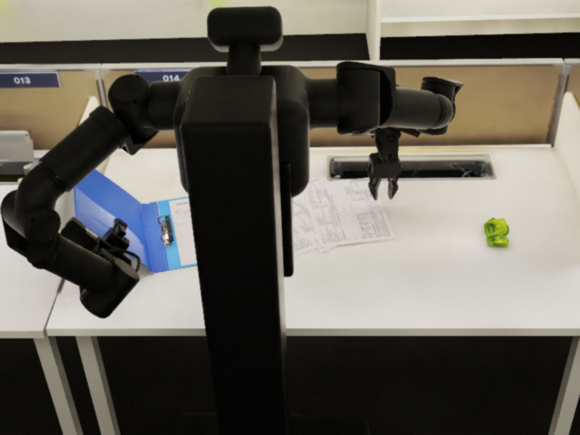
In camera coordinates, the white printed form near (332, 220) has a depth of 2.31 metres.
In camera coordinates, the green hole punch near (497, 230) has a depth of 2.21 metres.
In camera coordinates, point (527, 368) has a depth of 2.84 metres.
